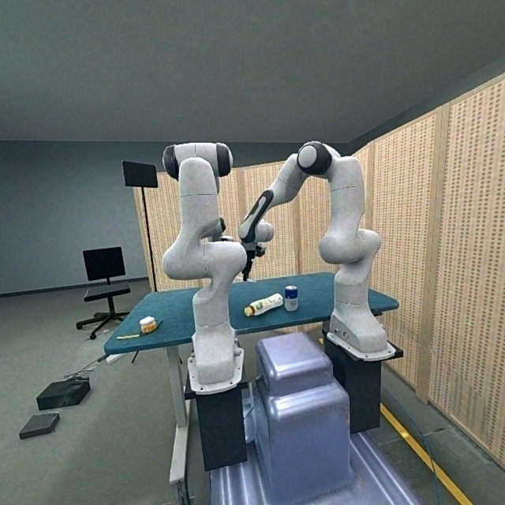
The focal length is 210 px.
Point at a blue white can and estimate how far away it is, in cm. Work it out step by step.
Position in the image: (291, 304)
Edges: (291, 285), (291, 311)
Span in the image = 311 - 285 = 26 px
True span ≈ 12.7 cm
Depth = focal length × true span / span in the image = 210 × 12.7 / 26 = 102.6 cm
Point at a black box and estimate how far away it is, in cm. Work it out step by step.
Position in the image: (76, 393)
Edges: (61, 381), (65, 407)
Span in the image = √((65 - 61)² + (407 - 381)²) = 26 px
True span ≈ 19.7 cm
Depth = focal length × true span / span in the image = 210 × 19.7 / 26 = 159.1 cm
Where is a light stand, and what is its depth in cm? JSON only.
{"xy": [139, 178], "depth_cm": 174.6}
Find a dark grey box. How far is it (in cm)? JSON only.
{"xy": [41, 423], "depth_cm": 133.5}
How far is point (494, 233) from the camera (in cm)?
92.5
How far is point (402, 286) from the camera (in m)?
1.422
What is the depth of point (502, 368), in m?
0.937
